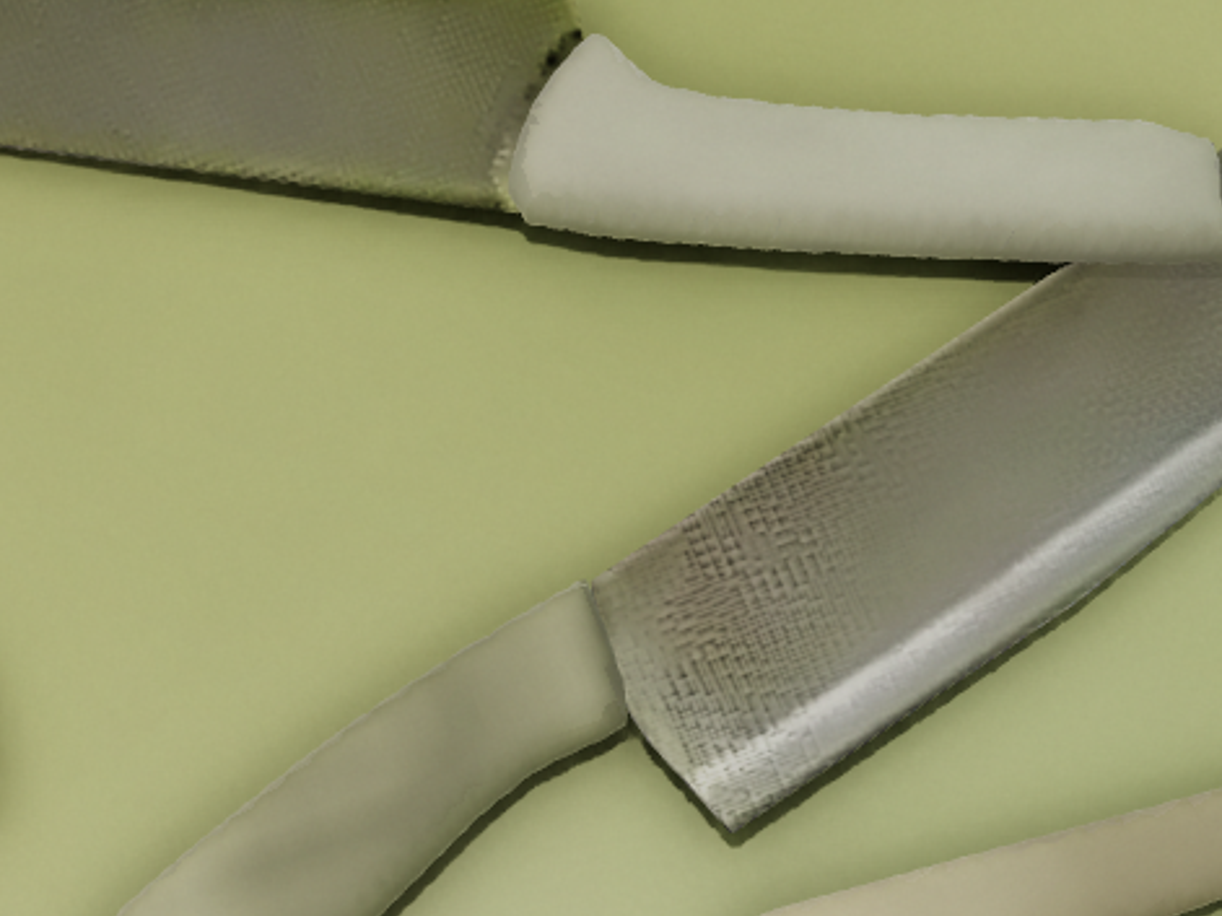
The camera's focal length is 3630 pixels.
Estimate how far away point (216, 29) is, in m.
0.68
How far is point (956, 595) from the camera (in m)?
0.64
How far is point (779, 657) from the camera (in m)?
0.64
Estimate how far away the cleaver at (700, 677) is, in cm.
65.5
